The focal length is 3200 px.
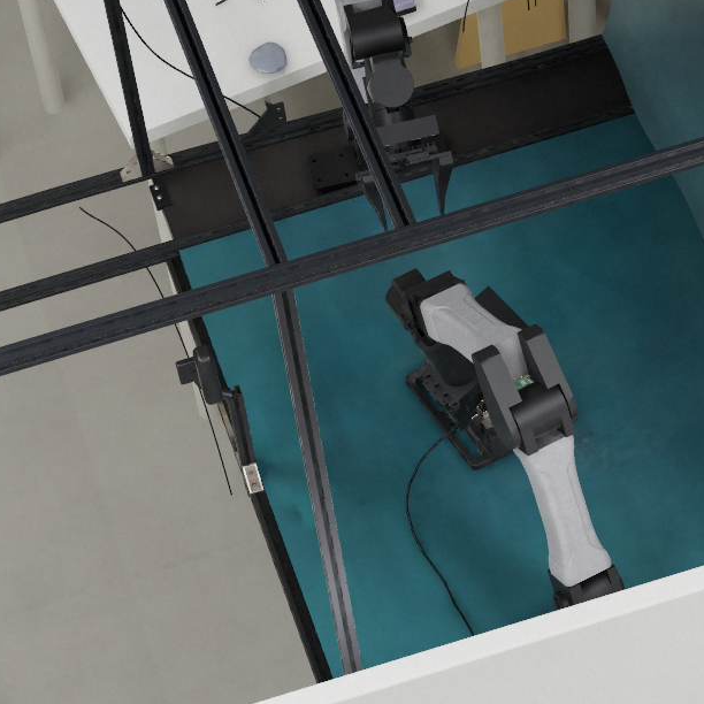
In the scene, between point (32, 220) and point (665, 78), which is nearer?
point (665, 78)

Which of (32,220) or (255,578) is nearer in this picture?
(255,578)

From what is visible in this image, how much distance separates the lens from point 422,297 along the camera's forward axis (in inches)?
156.98

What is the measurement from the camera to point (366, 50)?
4.179 m

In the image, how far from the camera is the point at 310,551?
418.9 cm

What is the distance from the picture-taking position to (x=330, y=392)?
14.318 feet

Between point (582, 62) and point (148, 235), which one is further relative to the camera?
point (148, 235)

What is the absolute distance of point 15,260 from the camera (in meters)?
5.606

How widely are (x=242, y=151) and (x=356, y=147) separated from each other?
1.361 metres

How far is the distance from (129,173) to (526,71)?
0.606m

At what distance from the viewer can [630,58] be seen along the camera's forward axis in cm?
464.7

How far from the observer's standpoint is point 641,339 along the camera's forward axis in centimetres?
436.8

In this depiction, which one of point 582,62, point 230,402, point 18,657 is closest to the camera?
point 230,402

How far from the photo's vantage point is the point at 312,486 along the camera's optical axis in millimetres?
3371

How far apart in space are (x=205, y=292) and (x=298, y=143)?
158.4cm

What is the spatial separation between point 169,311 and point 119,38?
4.622 ft

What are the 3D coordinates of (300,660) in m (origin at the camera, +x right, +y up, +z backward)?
(-0.080, -0.481, -4.981)

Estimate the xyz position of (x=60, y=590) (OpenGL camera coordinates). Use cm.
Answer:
(-46.6, -38.1, -512.0)

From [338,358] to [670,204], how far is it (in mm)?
531

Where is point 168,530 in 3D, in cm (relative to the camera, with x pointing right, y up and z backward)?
(-29.7, -28.9, -517.7)

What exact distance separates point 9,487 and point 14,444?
0.296 feet

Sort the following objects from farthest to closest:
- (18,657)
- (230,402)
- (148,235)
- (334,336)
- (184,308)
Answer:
1. (148,235)
2. (18,657)
3. (334,336)
4. (230,402)
5. (184,308)

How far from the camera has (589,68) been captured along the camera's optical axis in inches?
186.17
